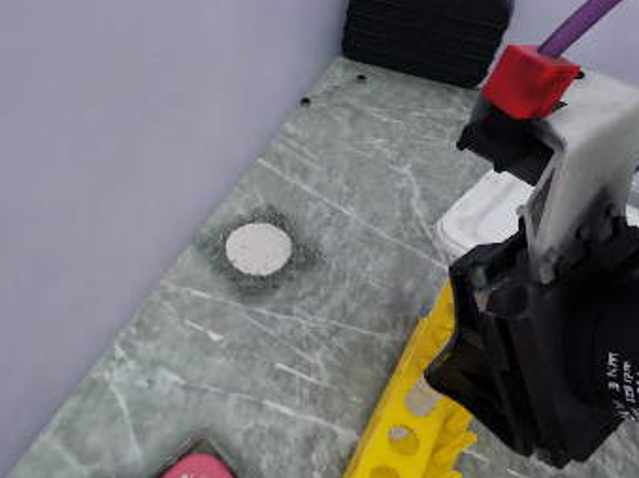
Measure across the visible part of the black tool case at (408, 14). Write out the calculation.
Real span ≈ 24.3 cm
Edge pixels: (348, 0), (503, 38)
Apparent span = √((503 - 348)² + (38 - 0)²) = 160 px
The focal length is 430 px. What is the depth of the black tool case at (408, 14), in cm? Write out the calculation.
Depth = focal length × real span / apparent span = 430 × 24.3 / 160 = 65.3 cm
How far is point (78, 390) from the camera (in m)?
0.414
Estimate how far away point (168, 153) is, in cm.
40.9
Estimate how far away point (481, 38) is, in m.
0.650
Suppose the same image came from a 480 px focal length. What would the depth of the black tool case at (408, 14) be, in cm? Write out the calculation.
Depth = focal length × real span / apparent span = 480 × 24.3 / 160 = 72.9 cm
